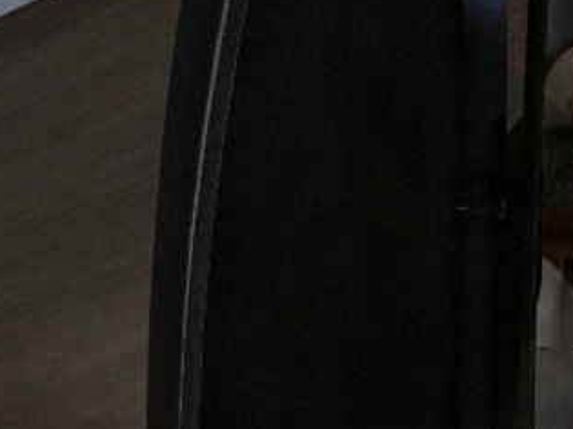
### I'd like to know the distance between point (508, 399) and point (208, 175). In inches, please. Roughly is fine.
12 inches

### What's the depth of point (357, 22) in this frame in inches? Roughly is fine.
15 inches

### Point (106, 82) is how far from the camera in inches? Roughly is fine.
44 inches

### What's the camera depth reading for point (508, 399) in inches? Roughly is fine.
20 inches

